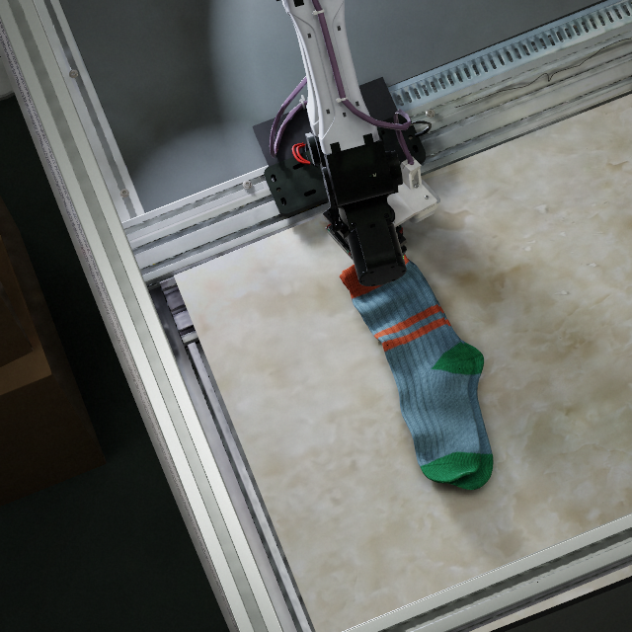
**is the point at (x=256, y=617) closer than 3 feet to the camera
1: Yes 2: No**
2: No

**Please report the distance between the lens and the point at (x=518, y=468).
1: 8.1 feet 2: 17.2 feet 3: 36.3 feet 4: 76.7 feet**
1: 8.1 feet

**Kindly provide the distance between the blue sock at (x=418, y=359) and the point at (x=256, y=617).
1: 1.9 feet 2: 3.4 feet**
2: 3.4 feet

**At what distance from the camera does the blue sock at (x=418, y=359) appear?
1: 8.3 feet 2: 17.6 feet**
1: 8.3 feet

